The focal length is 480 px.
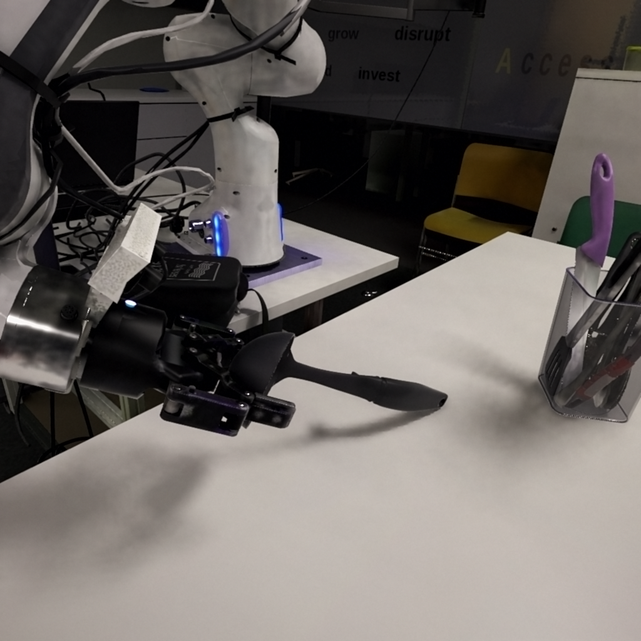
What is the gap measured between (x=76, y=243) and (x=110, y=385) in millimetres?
746

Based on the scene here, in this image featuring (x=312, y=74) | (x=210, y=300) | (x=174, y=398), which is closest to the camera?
(x=174, y=398)

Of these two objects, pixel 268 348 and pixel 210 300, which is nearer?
pixel 268 348

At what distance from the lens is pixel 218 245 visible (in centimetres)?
85.7

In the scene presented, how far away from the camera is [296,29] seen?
2.313 ft

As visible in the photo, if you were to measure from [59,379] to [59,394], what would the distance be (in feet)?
4.801

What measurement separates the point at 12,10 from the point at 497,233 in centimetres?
211.7

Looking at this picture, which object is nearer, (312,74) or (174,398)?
(174,398)

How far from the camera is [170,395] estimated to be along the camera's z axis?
34.2 cm

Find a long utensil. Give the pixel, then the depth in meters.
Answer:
(610, 292), 0.530 meters

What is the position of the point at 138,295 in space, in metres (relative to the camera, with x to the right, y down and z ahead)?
(-0.171, -0.023, 0.454)

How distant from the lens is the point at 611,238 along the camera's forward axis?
1.642 m

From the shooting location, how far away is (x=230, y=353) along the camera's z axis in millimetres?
454

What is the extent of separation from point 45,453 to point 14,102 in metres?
0.730

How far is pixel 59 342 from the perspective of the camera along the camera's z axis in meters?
0.333

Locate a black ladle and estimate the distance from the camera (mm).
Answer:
[253,362], 398 mm

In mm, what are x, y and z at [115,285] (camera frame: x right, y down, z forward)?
(-132, -23, 310)

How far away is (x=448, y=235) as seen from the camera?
2.181 meters

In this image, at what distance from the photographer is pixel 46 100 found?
27.4cm
